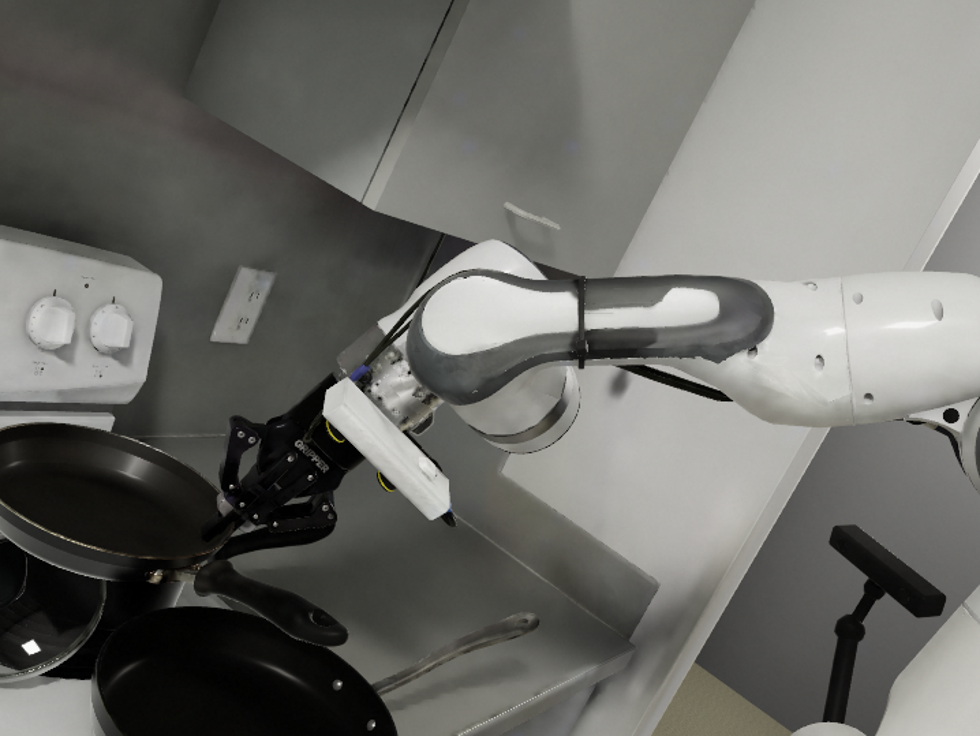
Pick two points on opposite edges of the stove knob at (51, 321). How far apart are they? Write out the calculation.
Physical size ≈ 5.5 cm
Endpoints: (51, 296), (51, 349)
Size in pixels = 349 - 296 = 53 px
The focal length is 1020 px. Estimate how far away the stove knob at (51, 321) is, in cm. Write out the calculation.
Distance from the camera = focal length * physical size / size in pixels = 1020 * 5.5 / 53 = 105.8 cm
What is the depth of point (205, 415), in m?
1.476
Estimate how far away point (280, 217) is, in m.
1.394
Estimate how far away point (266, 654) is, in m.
1.010
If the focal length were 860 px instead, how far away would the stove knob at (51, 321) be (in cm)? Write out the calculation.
Distance from the camera = focal length * physical size / size in pixels = 860 * 5.5 / 53 = 89.2 cm
